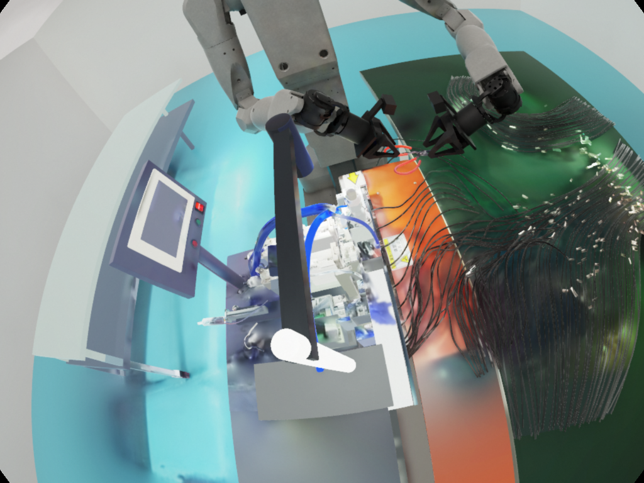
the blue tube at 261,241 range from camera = 523 mm
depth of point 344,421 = 539 mm
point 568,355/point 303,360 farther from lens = Point 568,355
